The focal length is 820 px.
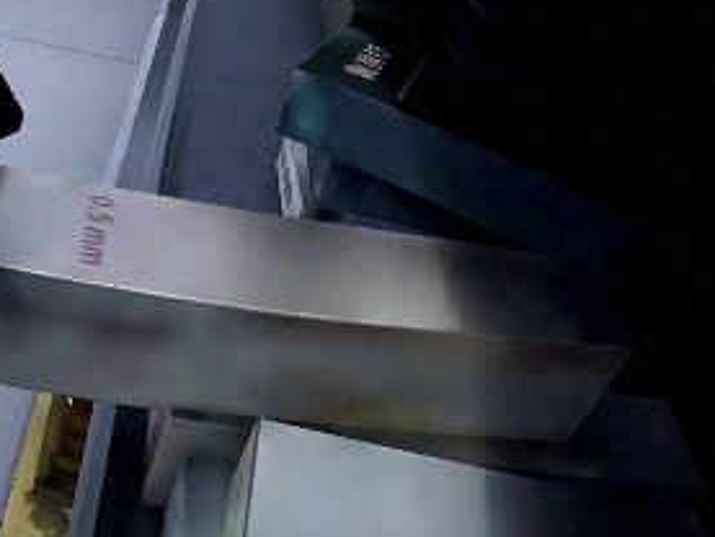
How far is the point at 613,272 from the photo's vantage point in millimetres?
461

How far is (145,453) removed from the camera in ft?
0.83

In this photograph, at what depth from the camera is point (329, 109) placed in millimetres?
330

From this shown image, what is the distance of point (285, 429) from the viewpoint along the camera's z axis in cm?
20.3

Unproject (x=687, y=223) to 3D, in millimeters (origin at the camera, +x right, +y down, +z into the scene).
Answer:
(236, -30, 551)

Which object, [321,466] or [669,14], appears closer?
[321,466]

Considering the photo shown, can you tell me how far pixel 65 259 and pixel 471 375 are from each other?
115 millimetres

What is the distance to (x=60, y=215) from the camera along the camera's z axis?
197 mm

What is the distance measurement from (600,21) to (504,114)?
1.401 ft

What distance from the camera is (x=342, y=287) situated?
215mm

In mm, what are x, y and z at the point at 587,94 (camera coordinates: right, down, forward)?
(163, -119, 550)

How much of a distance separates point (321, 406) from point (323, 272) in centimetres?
3.8

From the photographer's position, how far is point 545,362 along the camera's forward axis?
0.763ft

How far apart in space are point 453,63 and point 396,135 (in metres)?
0.24

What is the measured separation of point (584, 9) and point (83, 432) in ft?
1.95

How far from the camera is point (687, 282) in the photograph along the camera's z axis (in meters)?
0.49

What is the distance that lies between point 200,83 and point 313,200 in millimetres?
159

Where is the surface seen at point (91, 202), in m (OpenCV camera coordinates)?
(-0.069, -0.017, 0.206)

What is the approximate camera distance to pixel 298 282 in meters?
0.21

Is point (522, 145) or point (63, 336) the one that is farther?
point (522, 145)

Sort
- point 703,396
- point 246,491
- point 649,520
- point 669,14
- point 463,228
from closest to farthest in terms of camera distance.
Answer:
point 246,491 → point 649,520 → point 463,228 → point 703,396 → point 669,14

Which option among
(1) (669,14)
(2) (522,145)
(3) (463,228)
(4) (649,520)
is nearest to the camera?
(4) (649,520)
